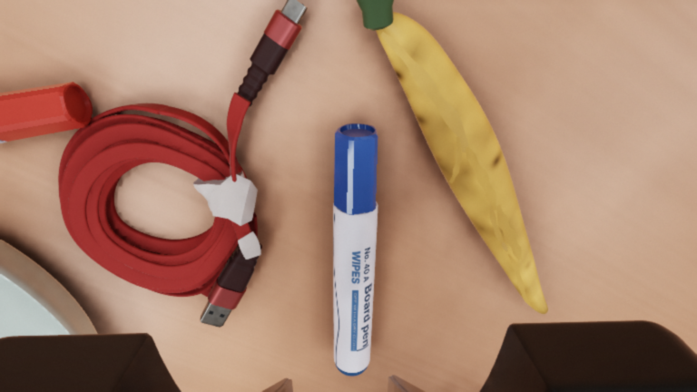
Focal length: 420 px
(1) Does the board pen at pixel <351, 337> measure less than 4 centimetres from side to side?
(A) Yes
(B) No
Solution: A
